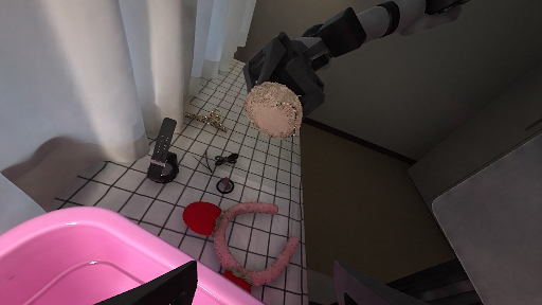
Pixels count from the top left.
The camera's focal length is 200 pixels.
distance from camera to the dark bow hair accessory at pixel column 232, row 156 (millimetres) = 514
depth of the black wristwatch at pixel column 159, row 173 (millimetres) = 367
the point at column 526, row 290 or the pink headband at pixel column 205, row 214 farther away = pink headband at pixel column 205, row 214
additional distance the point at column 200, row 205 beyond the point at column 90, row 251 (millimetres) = 178
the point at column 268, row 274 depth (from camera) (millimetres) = 325
